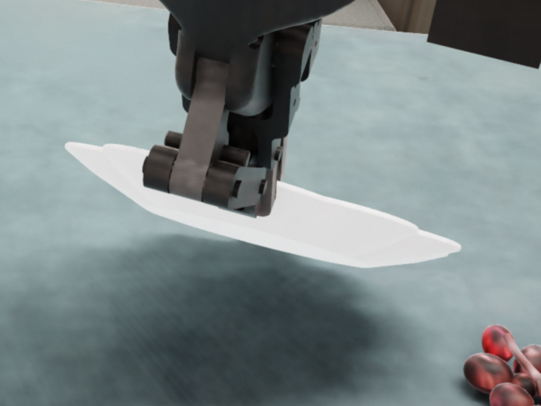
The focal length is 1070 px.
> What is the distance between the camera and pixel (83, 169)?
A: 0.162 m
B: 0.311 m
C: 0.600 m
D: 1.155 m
C
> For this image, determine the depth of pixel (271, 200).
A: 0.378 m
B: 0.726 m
A
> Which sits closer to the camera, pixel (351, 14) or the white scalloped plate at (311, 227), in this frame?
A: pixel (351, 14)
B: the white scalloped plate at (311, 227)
B
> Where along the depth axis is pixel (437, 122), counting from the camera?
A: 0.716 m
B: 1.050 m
A
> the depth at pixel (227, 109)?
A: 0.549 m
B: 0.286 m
B
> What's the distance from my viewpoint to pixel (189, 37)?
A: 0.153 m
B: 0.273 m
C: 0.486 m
B
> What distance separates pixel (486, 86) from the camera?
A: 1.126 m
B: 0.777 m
B
